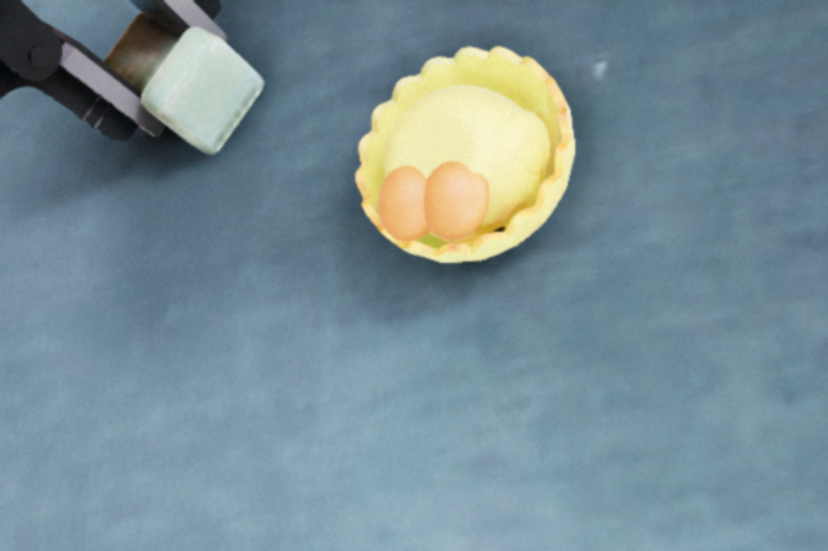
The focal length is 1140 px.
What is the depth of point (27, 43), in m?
0.25
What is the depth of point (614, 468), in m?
0.21
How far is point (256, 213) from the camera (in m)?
0.27
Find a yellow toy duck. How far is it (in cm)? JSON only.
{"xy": [470, 187], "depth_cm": 21.1}
